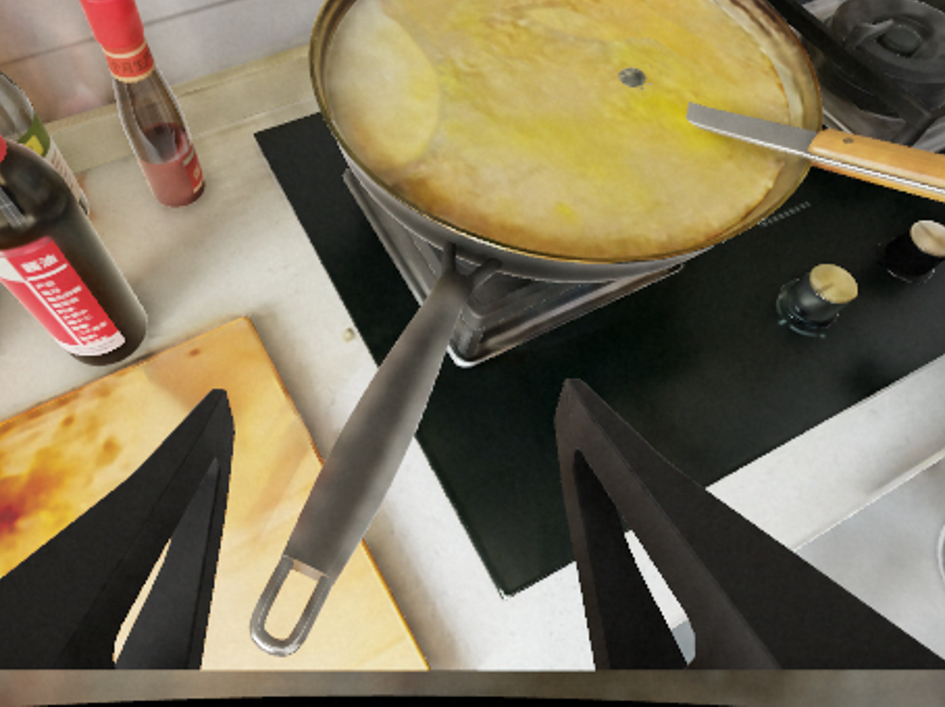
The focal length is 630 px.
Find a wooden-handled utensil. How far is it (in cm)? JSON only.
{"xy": [864, 152], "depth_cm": 34.4}
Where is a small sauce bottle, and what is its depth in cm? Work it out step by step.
Location: (167, 169)
Endpoints: (124, 131), (182, 112)
Size in the image = sqrt((182 - 124)^2 + (131 - 112)^2) = 61 px
Actual size: about 4.6 cm
Distance from the camera = focal length * actual size / size in the image = 630 * 4.6 / 61 = 47.5 cm
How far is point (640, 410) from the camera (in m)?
0.47
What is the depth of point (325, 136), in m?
0.59
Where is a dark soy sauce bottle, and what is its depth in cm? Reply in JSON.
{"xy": [40, 227], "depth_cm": 34.8}
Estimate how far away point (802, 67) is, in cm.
40.7
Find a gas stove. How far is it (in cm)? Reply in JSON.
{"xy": [887, 90], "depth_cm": 55.8}
